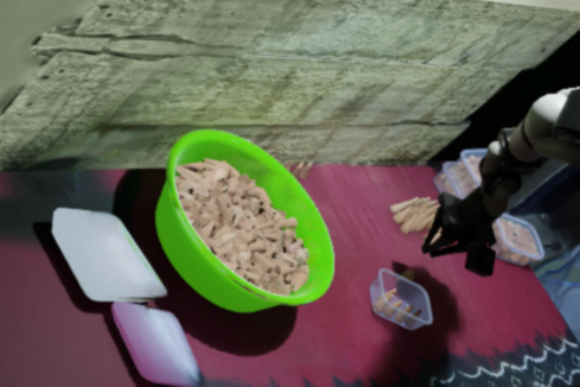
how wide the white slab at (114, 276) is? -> 0.15 meters
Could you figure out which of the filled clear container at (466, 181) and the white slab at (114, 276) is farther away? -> the filled clear container
